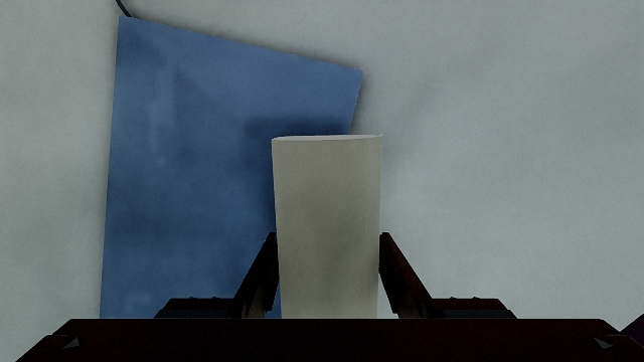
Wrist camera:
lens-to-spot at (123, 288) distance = 224 mm
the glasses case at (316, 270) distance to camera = 155 mm
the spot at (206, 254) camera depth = 215 mm
